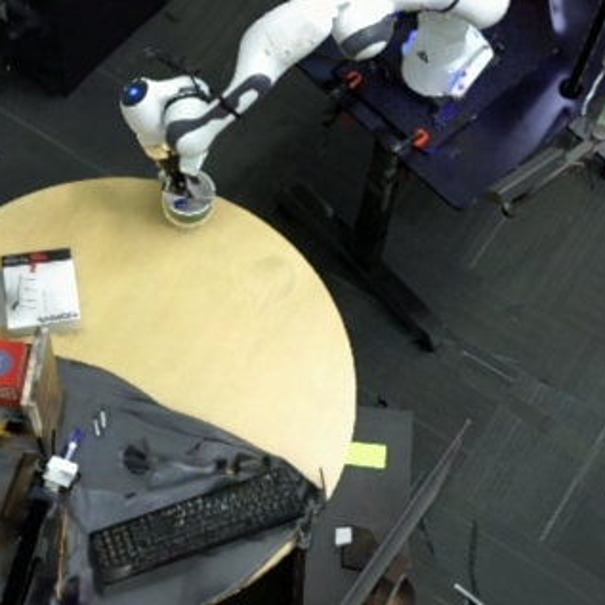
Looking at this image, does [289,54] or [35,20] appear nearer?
[289,54]

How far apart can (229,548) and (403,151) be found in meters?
1.02

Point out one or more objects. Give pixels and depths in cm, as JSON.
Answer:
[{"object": "grey cloth", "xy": [180, 441], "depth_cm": 312.3}, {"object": "keyboard", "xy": [254, 502], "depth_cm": 301.7}]

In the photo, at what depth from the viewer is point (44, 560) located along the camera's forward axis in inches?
115.63

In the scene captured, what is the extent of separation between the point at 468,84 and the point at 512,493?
113.4 centimetres

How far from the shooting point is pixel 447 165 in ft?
11.11

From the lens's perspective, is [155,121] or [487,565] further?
[487,565]

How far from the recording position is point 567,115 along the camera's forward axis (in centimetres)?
347.5

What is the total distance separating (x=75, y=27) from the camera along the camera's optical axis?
409.6 cm

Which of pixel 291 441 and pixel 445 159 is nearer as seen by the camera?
pixel 291 441

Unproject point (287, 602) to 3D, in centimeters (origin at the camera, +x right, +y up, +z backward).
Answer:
(-3.9, -76.6, -373.0)

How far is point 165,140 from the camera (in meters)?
2.99

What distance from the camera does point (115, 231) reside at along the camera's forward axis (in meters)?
3.35

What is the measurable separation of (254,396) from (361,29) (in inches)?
32.78

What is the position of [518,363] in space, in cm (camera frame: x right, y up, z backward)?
(59.3, -16.9, -407.5)

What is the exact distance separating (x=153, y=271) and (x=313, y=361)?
16.56 inches

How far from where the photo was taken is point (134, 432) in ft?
10.25

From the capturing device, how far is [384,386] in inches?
158.09
